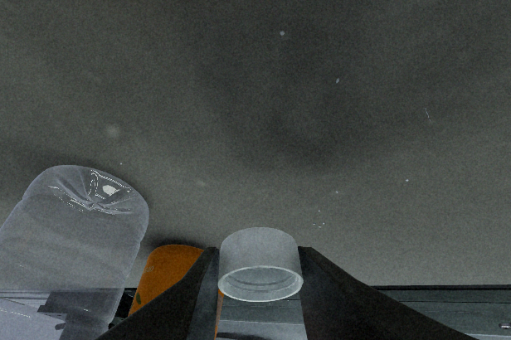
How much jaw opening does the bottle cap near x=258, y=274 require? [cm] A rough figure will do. I'd put it at 3cm.
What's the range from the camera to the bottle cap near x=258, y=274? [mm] It's about 126mm away.
